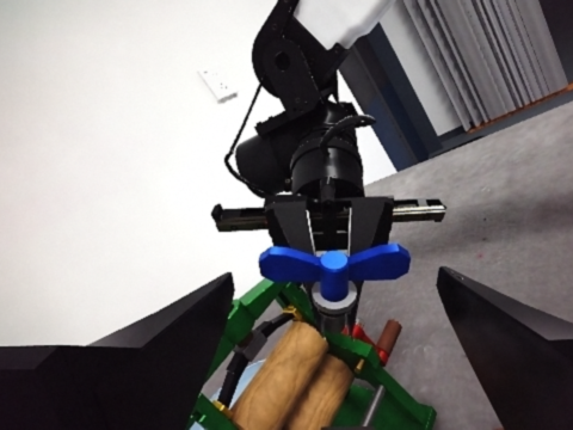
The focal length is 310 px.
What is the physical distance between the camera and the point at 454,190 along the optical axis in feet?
1.93

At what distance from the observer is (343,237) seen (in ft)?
0.95

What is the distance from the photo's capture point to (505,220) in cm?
42.2

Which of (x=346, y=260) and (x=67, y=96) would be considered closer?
(x=346, y=260)

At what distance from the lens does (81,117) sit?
25.21 inches

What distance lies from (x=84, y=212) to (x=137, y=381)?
2.011 ft

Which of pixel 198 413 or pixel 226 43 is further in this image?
pixel 226 43

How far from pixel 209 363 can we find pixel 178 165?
68.6 centimetres

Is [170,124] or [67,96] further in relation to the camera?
[170,124]

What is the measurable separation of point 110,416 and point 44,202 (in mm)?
617

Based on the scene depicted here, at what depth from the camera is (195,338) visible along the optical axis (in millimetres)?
102

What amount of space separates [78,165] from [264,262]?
0.60m

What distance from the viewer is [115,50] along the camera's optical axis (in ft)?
2.37

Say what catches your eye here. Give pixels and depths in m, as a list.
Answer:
- screw (295, 266): 0.148 m
- roller (276, 384): 0.236 m
- black curved bracket (240, 355): 0.237 m

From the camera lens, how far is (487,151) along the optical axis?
0.64m

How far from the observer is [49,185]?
577mm

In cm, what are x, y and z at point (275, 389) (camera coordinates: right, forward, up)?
(-0.7, 23.3, -13.1)

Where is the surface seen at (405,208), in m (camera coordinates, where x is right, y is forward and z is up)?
(0.087, 0.215, 0.005)
